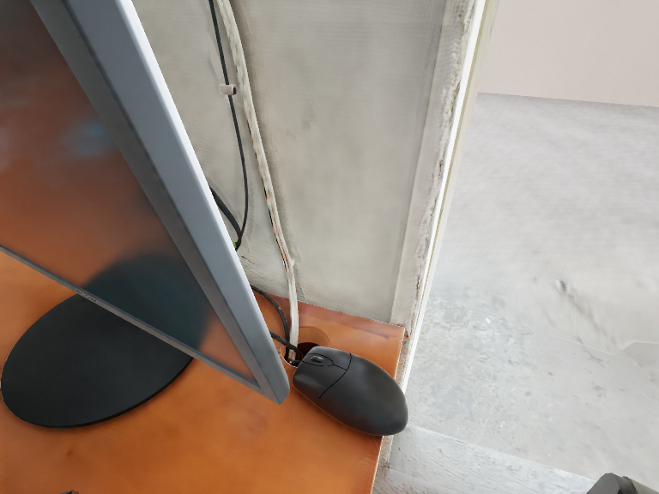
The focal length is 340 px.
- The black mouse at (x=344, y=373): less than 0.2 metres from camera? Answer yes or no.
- No
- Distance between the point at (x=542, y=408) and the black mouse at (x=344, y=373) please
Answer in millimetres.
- 1117 millimetres
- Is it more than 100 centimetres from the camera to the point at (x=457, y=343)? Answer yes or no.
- Yes
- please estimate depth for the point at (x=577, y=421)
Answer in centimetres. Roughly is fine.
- 107 centimetres
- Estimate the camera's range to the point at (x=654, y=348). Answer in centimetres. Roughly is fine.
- 130 centimetres
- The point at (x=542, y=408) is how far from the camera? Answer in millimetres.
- 1107 millimetres
